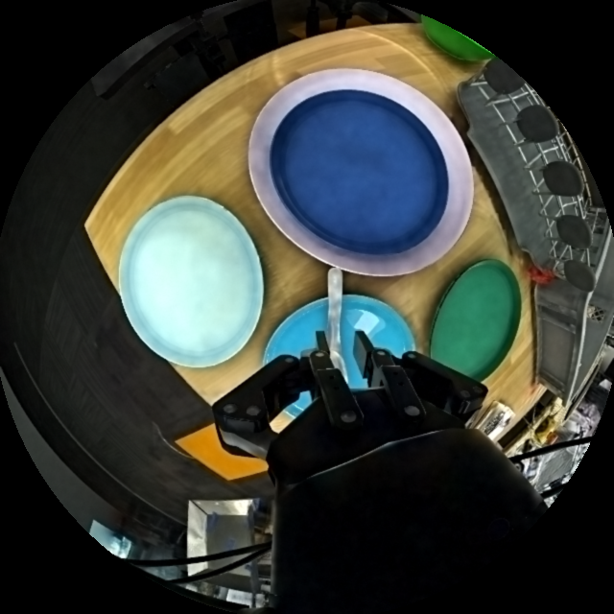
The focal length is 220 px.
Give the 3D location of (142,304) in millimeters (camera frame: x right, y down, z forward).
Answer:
(-204, -3, 215)

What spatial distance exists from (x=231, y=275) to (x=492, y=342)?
0.369m

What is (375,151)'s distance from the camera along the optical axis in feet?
0.575

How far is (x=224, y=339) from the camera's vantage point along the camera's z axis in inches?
8.97

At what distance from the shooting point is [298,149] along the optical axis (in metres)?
0.174

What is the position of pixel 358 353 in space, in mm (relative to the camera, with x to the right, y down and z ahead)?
(39, 35, 157)

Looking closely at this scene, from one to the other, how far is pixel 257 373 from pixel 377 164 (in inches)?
8.54

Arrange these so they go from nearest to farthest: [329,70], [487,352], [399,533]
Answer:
[399,533] → [329,70] → [487,352]

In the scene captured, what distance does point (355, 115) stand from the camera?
0.534 ft

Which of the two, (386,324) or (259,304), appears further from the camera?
(386,324)

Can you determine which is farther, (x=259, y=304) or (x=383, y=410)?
(x=259, y=304)

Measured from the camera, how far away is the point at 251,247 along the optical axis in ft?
0.617

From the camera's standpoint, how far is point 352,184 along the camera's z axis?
0.186 m

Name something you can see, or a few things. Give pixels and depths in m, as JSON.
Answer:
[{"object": "light turquoise plate", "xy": [176, 283], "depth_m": 0.209}, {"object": "dish rack", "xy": [521, 196], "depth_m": 0.165}, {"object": "blue plate", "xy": [322, 148], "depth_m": 0.174}, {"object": "dark green plate", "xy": [475, 324], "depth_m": 0.230}]

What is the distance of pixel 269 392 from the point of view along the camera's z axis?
96mm

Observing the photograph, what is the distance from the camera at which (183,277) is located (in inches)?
8.16

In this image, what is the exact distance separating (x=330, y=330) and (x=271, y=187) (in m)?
0.152

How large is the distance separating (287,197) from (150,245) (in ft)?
0.542
